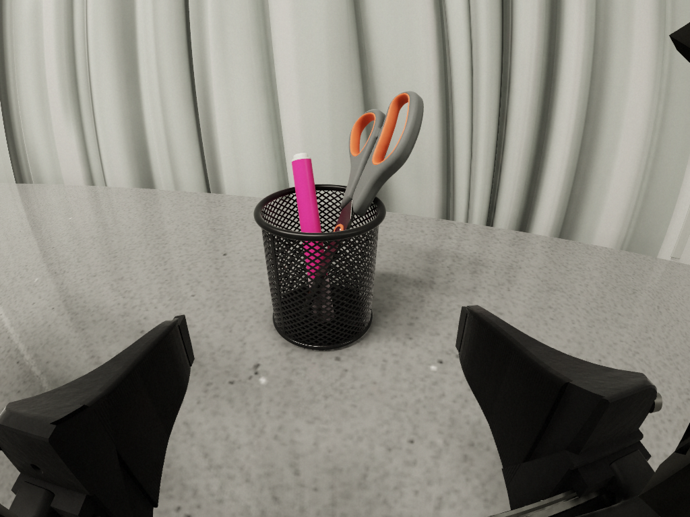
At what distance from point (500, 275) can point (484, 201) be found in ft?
0.498

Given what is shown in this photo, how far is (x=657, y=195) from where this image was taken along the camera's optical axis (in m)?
0.389

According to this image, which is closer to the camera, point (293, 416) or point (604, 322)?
point (293, 416)

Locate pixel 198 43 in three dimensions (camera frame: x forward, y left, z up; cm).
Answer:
(45.1, 22.8, 33.5)

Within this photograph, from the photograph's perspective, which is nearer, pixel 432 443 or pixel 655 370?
pixel 432 443

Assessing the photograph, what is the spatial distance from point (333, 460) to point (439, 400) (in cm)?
8.3

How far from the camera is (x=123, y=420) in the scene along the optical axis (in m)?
0.070

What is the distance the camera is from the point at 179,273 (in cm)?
34.9

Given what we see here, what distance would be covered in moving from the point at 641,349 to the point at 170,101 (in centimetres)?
72.4

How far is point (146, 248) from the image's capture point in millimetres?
394

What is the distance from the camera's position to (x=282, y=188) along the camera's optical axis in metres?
0.559

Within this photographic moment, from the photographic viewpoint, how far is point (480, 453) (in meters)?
0.184

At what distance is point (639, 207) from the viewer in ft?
1.331

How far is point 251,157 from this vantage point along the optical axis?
0.525m

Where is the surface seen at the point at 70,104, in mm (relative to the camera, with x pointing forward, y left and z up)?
(565, 603, 340)

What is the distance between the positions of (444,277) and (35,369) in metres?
0.399

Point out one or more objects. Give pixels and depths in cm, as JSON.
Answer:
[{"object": "pink pen", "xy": [300, 168], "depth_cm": 26.2}, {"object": "black mesh bin", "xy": [346, 328], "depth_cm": 25.8}]

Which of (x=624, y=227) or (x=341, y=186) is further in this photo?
(x=624, y=227)
